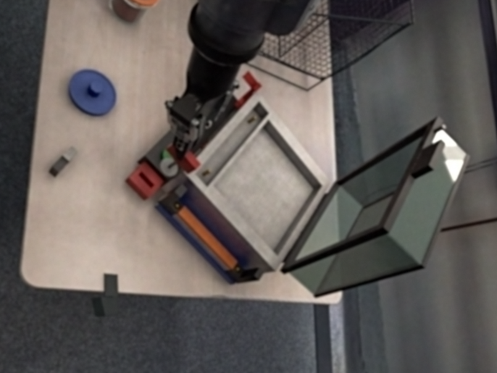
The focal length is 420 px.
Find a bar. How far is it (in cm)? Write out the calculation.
Pixel: (177, 192)
Endpoints: (168, 191), (253, 281)
Apparent span = sqrt((253 - 168)^2 + (281 - 191)^2) = 124 px
Actual span: about 18.9 cm
Distance from the camera = focal length * actual span / apparent span = 420 * 18.9 / 124 = 64.0 cm
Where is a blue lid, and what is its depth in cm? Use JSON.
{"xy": [88, 84], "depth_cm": 61.4}
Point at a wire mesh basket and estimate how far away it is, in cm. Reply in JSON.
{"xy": [282, 62], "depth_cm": 78.5}
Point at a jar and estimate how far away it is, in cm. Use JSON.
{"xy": [118, 7], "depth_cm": 64.8}
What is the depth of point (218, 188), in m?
0.640
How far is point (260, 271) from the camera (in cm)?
63.3
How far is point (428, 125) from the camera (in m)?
0.557
